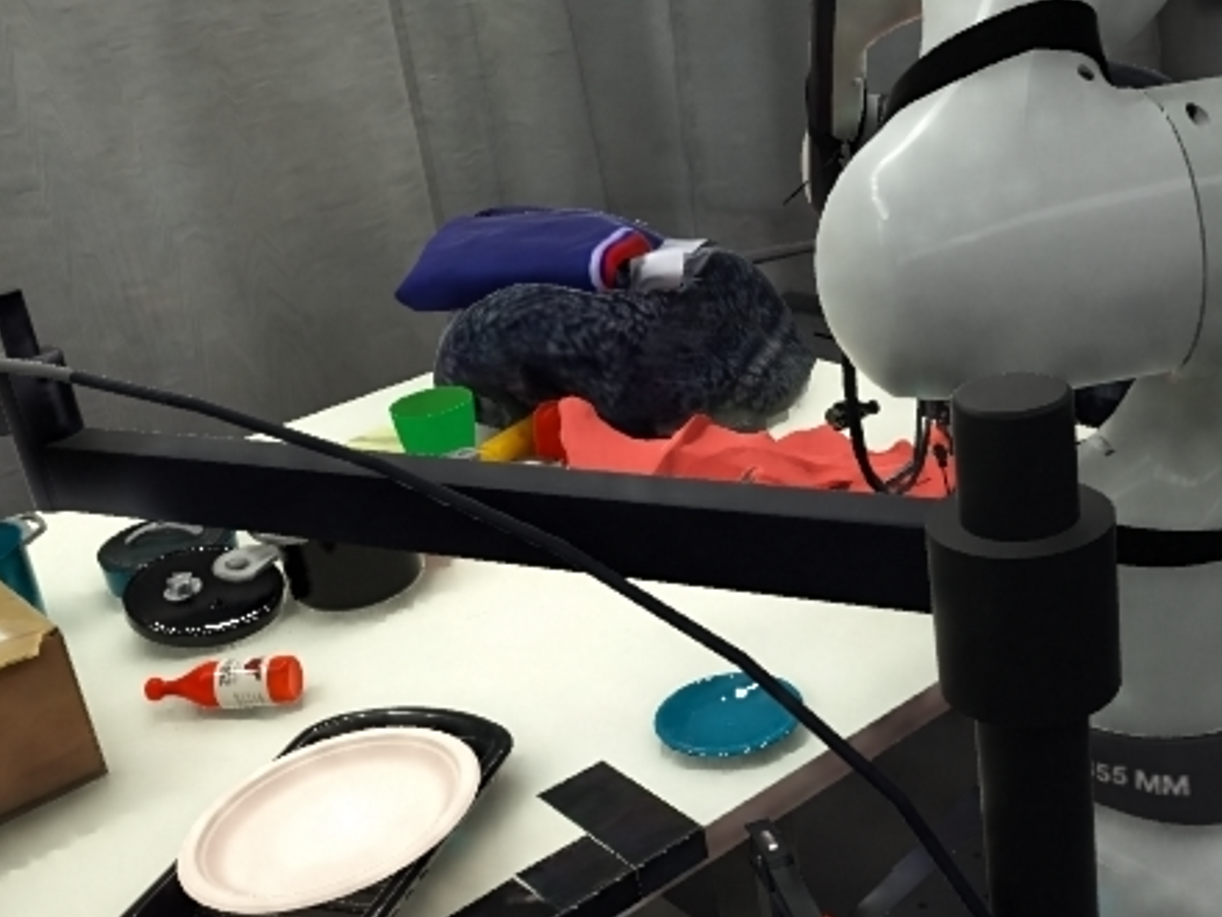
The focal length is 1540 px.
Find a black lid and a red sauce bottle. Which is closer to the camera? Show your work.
Black lid: pixel (215, 582), depth ≈ 123.1 cm
Red sauce bottle: pixel (209, 679), depth ≈ 108.9 cm
Depths: 108.9 < 123.1
Closer: red sauce bottle
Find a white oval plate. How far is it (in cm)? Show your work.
Position in the image: (259, 848)
Opposite edges: (180, 883), (474, 757)
Apparent size = √((474 - 180)² + (883 - 757)²) = 320 px
True size ≈ 17.4 cm
Distance from the camera = focal length · true size / apparent size = 1540 · 17.4 / 320 = 83.7 cm
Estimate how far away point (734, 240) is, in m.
2.443
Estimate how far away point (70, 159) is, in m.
1.690
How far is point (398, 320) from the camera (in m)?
1.995
